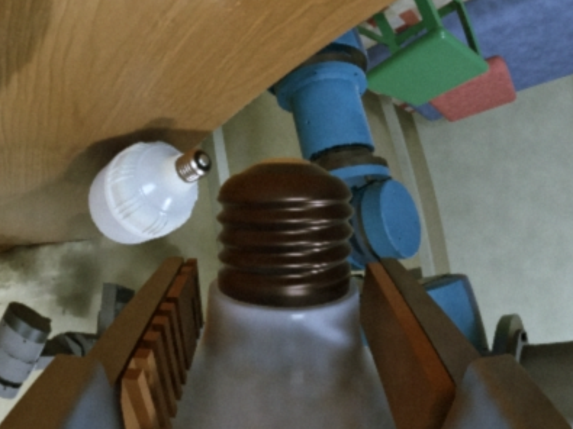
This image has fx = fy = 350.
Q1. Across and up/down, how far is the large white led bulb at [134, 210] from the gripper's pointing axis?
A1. left: 12.6 cm, down: 4.1 cm

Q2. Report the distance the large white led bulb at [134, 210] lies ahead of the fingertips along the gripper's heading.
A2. 21.6 cm

